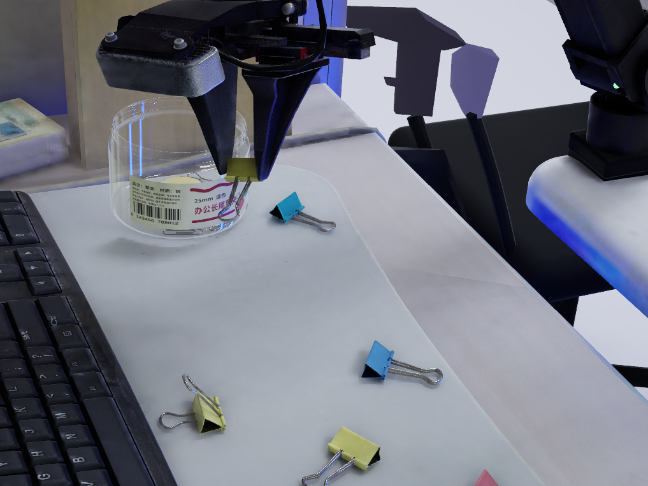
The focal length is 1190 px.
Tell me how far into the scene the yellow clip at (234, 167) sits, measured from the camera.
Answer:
758 mm
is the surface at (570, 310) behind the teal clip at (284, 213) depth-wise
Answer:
Yes
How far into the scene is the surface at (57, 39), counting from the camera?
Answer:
1135 mm
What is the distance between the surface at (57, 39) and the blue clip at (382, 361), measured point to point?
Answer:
563 mm
